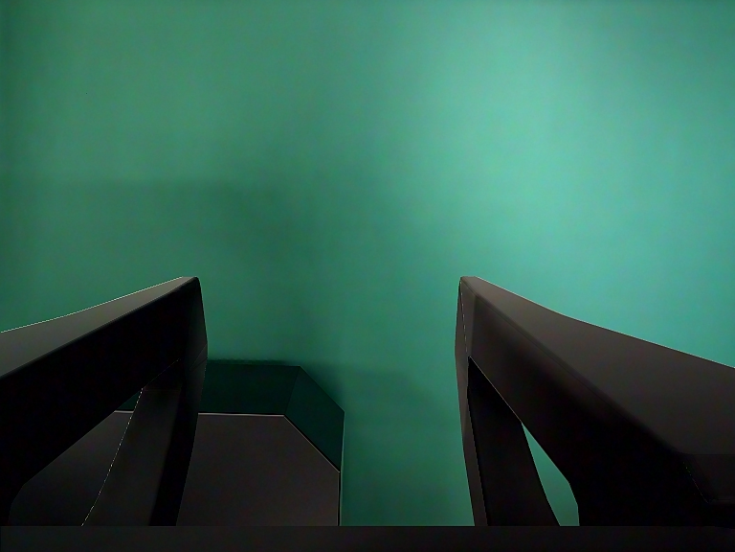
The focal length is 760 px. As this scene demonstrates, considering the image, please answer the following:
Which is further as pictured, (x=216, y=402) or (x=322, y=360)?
(x=322, y=360)

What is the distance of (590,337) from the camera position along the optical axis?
0.072 meters

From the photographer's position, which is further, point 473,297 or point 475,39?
point 475,39

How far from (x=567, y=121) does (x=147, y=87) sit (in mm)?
557

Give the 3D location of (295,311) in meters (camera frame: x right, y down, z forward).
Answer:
(-0.099, 0.049, 1.036)

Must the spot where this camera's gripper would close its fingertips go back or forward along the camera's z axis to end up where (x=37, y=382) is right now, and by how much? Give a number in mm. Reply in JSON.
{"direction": "back", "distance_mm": 56}

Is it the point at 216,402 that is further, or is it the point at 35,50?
the point at 35,50

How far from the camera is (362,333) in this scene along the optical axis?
3.416ft

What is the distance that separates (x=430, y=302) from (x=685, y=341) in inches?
14.12

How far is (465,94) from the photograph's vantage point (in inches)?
39.39

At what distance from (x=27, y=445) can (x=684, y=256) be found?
1.074m

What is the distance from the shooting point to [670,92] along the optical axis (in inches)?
39.48

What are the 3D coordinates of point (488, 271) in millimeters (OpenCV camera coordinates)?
(165, -6, 1032)

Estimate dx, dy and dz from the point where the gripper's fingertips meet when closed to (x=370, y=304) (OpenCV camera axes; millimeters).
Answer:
(10, 33, 917)

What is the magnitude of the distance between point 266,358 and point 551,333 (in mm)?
990

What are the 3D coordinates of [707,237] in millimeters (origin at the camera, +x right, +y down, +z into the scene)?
(462, -53, 1028)

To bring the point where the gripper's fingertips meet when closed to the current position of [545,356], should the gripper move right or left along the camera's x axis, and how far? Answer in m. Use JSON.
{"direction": "right", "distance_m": 0.022}

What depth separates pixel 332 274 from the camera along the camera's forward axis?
3.379 feet

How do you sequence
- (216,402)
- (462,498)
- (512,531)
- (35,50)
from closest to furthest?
(512,531)
(216,402)
(35,50)
(462,498)

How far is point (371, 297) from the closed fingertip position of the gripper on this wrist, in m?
0.916

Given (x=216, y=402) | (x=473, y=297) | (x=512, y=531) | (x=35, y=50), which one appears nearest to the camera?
(x=512, y=531)

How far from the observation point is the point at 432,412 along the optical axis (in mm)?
1057

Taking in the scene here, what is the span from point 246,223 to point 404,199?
215 millimetres

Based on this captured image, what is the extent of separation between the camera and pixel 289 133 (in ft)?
3.297

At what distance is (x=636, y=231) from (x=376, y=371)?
402mm

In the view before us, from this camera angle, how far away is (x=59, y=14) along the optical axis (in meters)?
0.982

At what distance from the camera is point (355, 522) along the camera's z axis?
1077 millimetres
